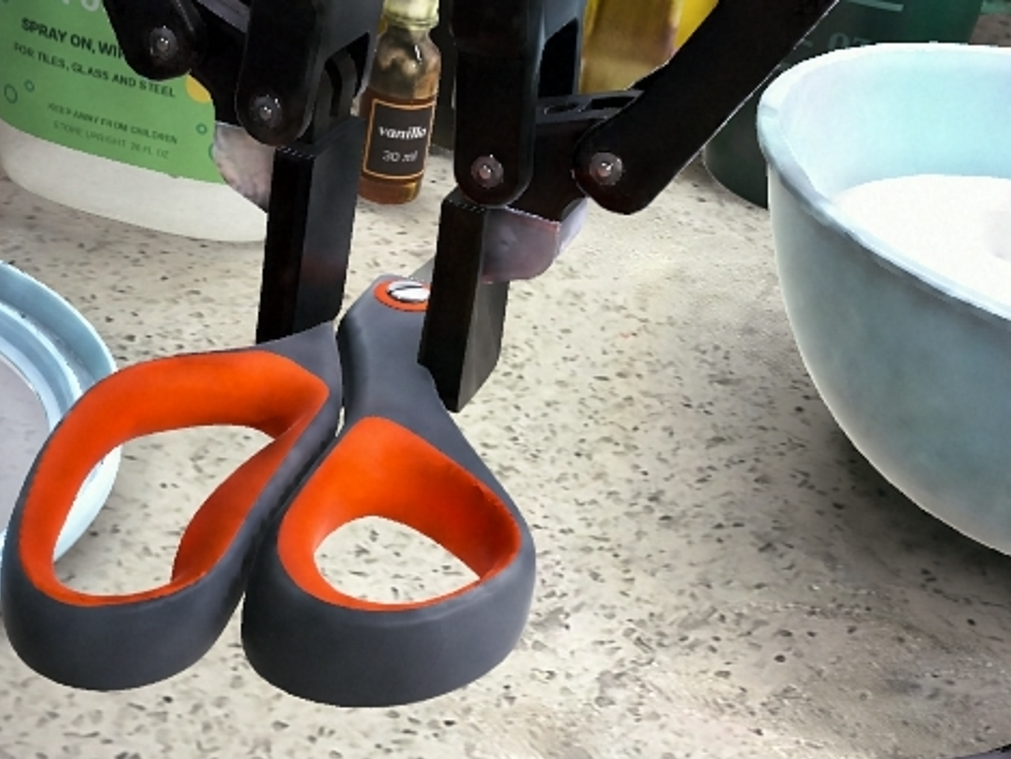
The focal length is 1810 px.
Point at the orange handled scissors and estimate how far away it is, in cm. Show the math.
Position in the image: (254, 512)
Edge pixels: (4, 628), (482, 460)
Apparent size = √((482 − 4)² + (628 − 460)²) = 507 px
Physical size ≈ 7.3 cm
Depth = focal length × physical size ÷ apparent size = 1810 × 7.3 ÷ 507 = 26.1 cm
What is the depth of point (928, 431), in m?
0.448
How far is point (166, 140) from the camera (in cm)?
55.4
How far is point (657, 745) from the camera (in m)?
0.409
